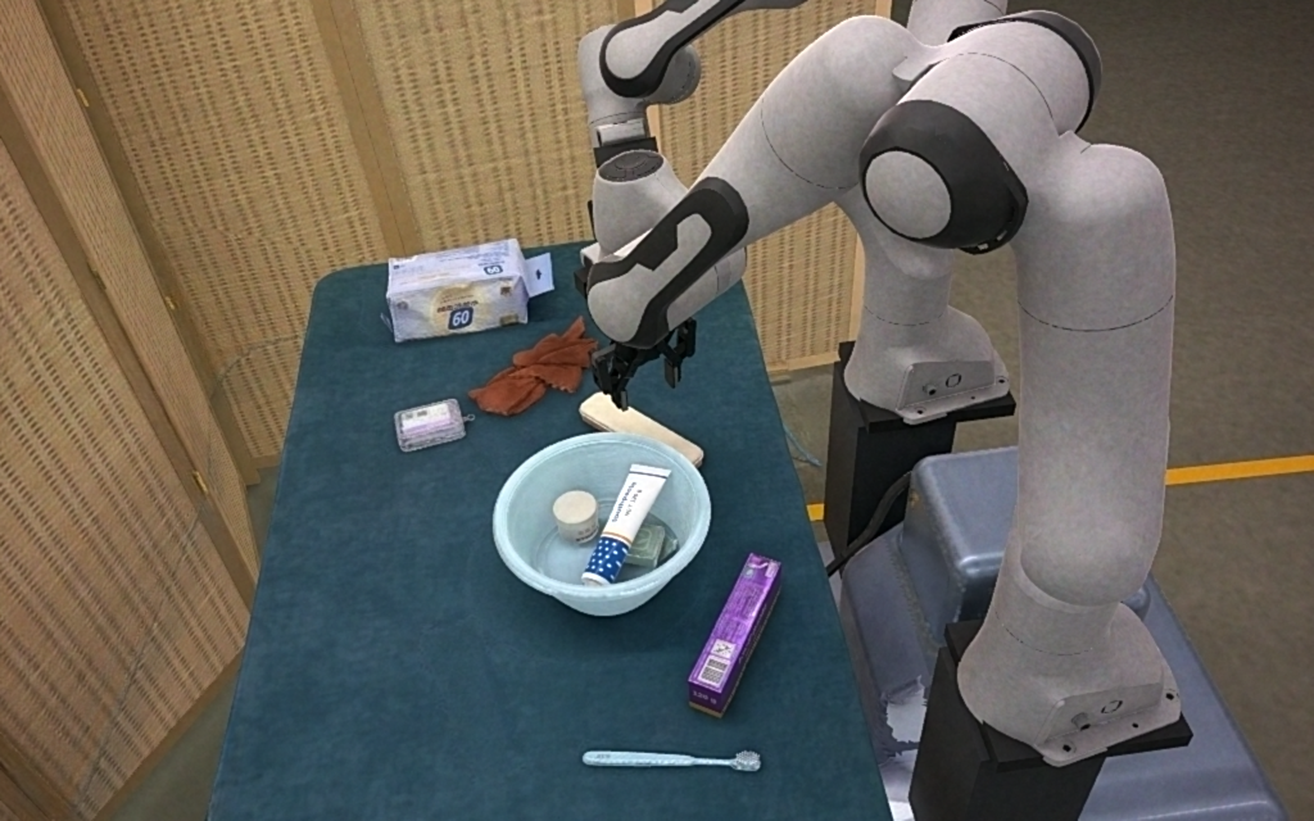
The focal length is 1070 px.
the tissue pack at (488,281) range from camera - 1.61 m
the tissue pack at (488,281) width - 0.13 m
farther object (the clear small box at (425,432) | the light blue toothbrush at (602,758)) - the clear small box
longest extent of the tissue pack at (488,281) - 0.25 m
